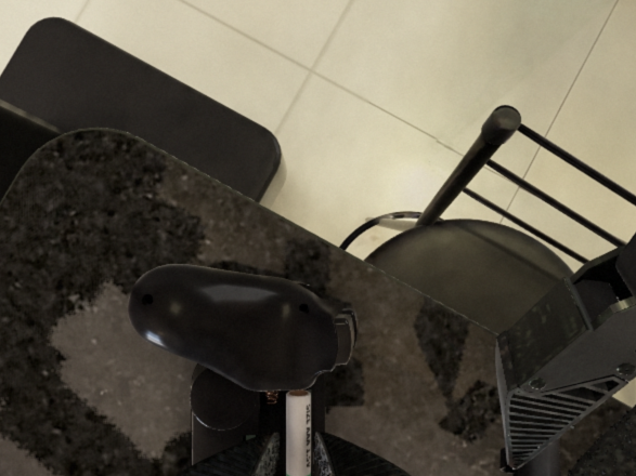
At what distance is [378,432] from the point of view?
0.235 metres

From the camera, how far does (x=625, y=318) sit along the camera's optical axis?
0.137m

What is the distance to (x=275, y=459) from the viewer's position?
189 millimetres

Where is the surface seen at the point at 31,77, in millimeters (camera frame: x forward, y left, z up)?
(977, 605, 340)

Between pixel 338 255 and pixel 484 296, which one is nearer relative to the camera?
pixel 338 255

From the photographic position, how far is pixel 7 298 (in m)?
0.236

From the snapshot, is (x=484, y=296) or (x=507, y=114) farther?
(x=484, y=296)

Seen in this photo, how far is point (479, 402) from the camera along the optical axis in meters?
0.236

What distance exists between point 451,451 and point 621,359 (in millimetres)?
117

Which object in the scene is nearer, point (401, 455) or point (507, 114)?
point (401, 455)

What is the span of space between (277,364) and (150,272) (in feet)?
0.213

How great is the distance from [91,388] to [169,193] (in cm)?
10.6

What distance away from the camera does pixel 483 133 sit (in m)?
0.360

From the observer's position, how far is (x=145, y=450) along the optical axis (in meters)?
0.234

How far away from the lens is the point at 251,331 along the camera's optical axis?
0.193 metres

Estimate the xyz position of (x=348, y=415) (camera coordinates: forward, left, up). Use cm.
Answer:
(23.6, -1.5, -8.9)

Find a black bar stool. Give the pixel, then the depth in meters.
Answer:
(496, 288), 0.551 meters

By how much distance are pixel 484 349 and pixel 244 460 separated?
5.20 inches
